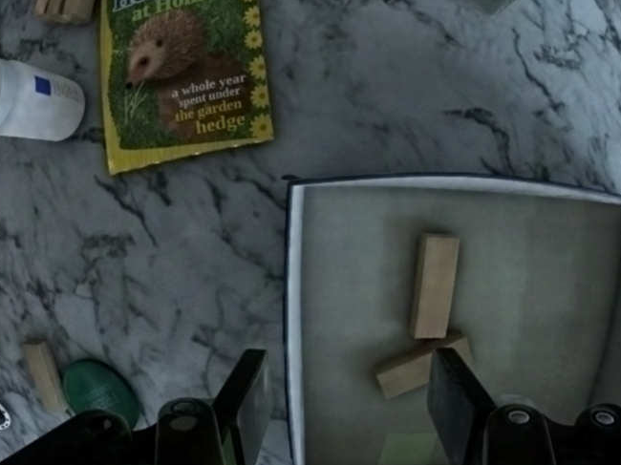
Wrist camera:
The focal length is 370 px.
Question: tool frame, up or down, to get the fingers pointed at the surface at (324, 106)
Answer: Up

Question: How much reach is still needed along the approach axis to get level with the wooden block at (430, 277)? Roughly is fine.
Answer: 14 centimeters

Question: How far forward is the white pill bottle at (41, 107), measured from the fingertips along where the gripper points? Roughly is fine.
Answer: 9 centimeters

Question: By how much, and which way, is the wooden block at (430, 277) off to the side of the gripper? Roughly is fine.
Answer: Right by 6 centimeters

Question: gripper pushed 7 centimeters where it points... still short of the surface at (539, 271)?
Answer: Yes

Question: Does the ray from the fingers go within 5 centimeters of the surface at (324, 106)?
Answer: No

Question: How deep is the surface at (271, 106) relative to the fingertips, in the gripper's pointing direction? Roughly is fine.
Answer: 15 centimeters

